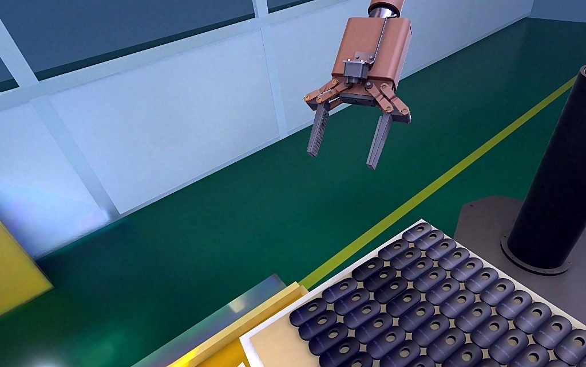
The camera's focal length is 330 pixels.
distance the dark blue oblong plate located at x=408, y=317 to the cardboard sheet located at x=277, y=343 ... 17.4 centimetres
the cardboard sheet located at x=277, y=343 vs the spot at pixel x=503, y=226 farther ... the spot at pixel x=503, y=226
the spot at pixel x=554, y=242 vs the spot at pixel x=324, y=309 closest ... the spot at pixel x=324, y=309
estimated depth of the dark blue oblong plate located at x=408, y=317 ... 42.8 centimetres
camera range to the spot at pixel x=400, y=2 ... 43.0 centimetres
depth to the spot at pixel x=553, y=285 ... 96.4 centimetres
